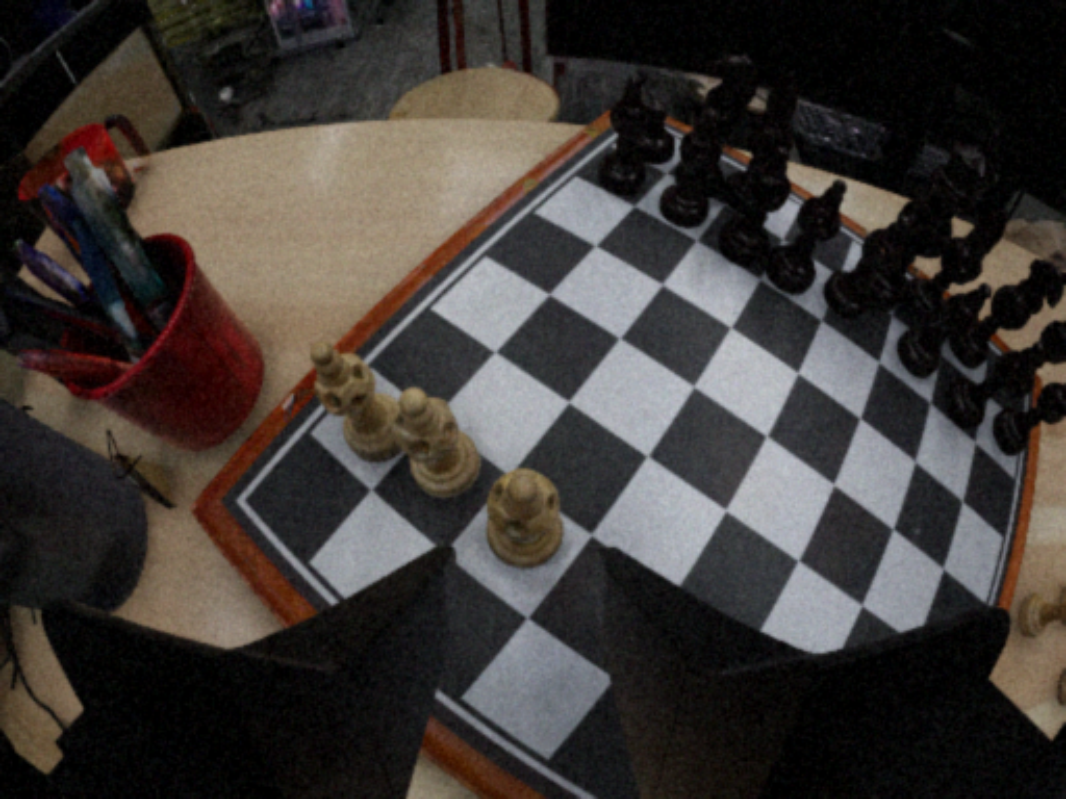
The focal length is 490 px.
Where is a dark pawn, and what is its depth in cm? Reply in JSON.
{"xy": [1019, 429], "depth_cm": 17.6}
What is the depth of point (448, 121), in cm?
32.0
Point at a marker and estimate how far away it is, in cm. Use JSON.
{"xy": [159, 306], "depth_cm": 18.0}
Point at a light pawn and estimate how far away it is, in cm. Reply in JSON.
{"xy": [523, 546], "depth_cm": 16.5}
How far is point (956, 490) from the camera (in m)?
0.181
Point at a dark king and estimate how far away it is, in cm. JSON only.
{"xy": [956, 192], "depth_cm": 14.8}
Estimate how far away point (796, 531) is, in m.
0.179
